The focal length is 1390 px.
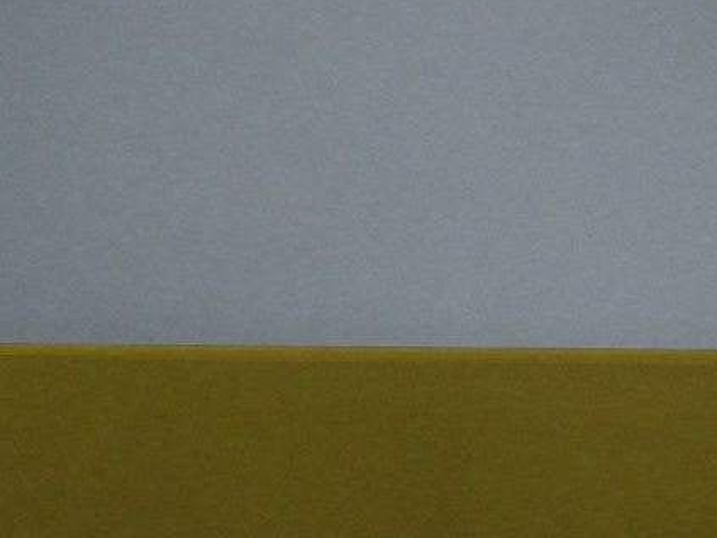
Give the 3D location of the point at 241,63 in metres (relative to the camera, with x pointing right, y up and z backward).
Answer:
(-0.014, 0.025, -0.174)

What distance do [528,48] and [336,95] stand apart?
25 mm

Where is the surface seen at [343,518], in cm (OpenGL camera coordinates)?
(-0.1, -1.5, -8.2)

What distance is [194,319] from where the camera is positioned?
162mm

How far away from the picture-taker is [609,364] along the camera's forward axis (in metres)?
0.085

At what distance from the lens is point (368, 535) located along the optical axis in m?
0.082

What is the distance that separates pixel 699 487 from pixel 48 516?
3.9 cm

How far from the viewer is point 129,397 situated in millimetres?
86

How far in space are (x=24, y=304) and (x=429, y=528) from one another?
0.093 meters

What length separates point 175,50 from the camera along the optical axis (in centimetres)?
17.6

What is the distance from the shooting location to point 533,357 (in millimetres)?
90

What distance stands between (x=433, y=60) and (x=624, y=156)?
1.05 inches

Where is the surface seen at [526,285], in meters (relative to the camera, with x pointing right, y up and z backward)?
(0.019, -0.002, -0.161)

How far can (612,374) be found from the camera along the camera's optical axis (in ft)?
0.277

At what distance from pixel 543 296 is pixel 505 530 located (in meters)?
0.081

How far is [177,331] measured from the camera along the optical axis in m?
0.161

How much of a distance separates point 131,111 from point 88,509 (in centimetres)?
9.6

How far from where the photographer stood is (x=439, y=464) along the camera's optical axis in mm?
83
